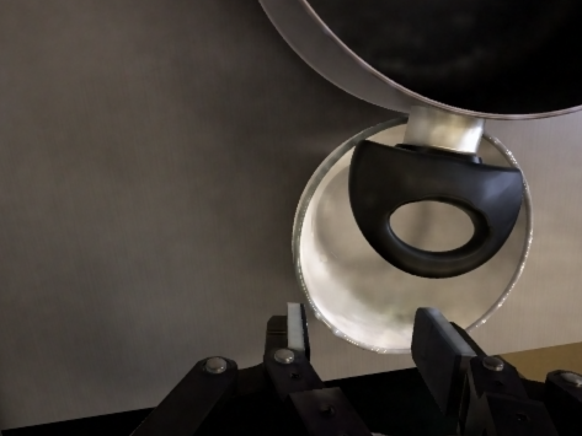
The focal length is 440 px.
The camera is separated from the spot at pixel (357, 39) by 28cm.
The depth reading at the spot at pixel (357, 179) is 19cm.
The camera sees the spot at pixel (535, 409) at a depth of 10cm.
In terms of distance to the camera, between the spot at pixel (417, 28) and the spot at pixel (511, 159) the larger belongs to the spot at pixel (417, 28).
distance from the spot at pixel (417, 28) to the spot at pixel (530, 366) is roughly 154cm
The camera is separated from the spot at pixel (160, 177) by 28cm.
